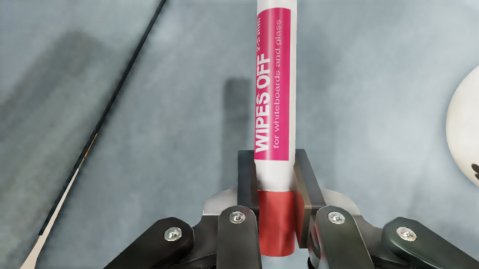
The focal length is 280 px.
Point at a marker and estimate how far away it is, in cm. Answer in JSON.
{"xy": [277, 48], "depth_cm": 11.1}
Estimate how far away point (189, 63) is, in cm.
18.4
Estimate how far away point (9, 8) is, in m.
0.11
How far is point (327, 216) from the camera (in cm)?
8.5
